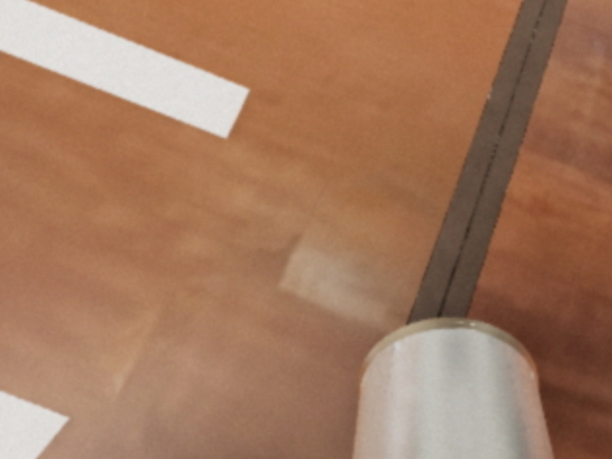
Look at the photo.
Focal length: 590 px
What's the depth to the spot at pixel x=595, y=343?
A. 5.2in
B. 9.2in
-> B. 9.2in
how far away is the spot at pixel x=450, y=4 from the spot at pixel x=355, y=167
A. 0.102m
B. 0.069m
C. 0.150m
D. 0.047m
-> A. 0.102m
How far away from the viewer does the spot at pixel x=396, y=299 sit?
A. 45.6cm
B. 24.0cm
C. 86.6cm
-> B. 24.0cm
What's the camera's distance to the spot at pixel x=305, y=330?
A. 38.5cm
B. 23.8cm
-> B. 23.8cm
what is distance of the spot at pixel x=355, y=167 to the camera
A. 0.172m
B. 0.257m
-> B. 0.257m
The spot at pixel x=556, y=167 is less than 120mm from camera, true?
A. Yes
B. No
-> B. No
